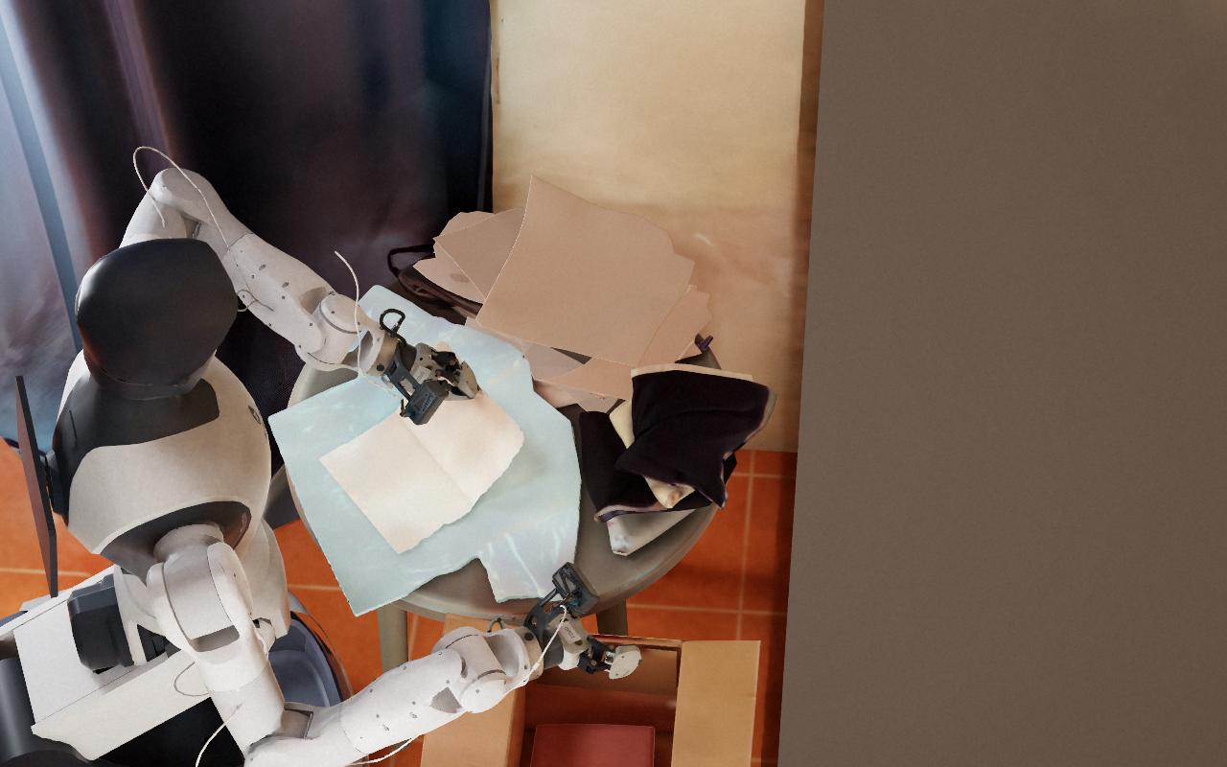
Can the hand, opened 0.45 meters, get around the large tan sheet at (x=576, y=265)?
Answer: yes
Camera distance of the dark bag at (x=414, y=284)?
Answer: The camera is 4.50 meters from the dark bag at (x=414, y=284).
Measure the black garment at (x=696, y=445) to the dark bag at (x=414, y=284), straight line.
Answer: It's about 0.63 meters.
